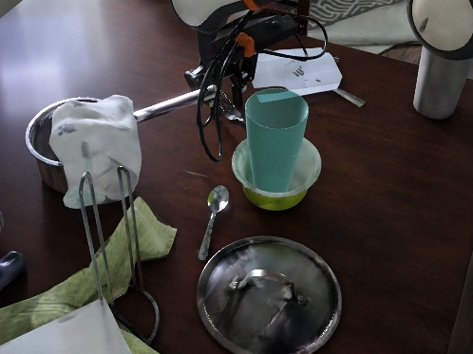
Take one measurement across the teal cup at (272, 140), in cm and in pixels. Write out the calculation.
Physical size ≈ 7.7 cm
Opposite edges: (248, 140), (302, 140)
Apparent size = 302 - 248 = 54 px
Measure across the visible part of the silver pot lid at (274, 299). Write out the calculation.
Physical size ≈ 19.2 cm
Opposite edges: (196, 299), (341, 299)
Apparent size = 341 - 196 = 145 px
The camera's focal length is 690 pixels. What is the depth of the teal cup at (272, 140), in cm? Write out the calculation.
Distance from the camera = focal length · physical size / apparent size = 690 · 7.7 / 54 = 98.4 cm
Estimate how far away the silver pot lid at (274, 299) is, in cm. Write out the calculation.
Distance from the camera = focal length · physical size / apparent size = 690 · 19.2 / 145 = 91.4 cm
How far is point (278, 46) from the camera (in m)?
1.357
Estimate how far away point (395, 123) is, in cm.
118.6
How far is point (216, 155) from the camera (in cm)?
113.4
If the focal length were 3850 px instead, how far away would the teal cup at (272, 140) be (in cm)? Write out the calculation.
Distance from the camera = focal length · physical size / apparent size = 3850 · 7.7 / 54 = 549.0 cm
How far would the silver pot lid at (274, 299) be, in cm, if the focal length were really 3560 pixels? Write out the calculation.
Distance from the camera = focal length · physical size / apparent size = 3560 · 19.2 / 145 = 471.4 cm
